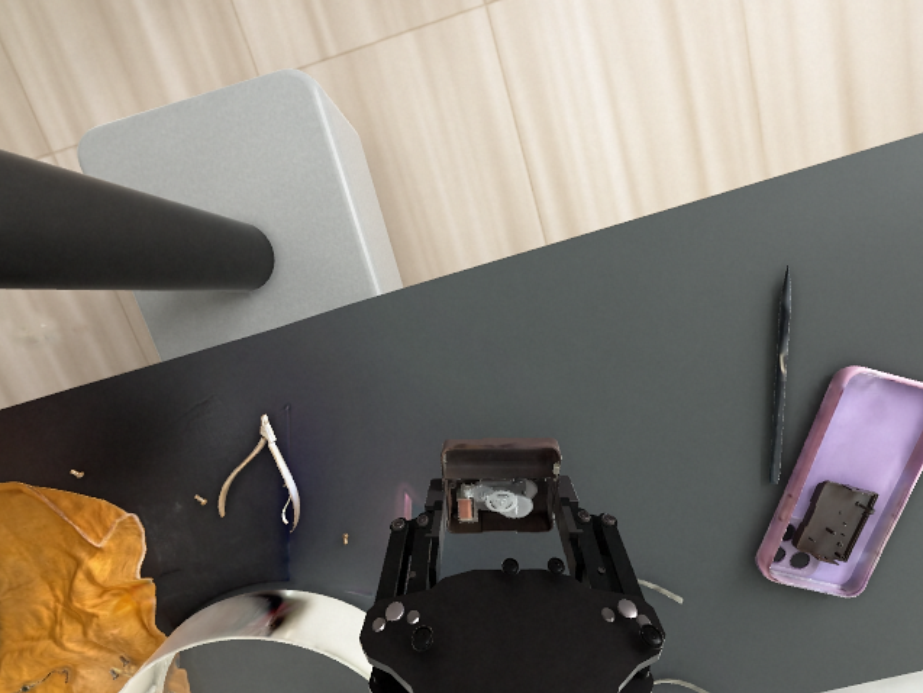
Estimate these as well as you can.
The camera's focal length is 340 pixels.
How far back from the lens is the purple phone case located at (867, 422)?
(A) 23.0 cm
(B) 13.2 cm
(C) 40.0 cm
(A)
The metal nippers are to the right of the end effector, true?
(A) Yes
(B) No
(B)
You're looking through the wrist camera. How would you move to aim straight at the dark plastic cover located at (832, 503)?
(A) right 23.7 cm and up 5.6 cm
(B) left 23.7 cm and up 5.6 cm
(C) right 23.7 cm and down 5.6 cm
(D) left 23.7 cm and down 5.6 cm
(C)
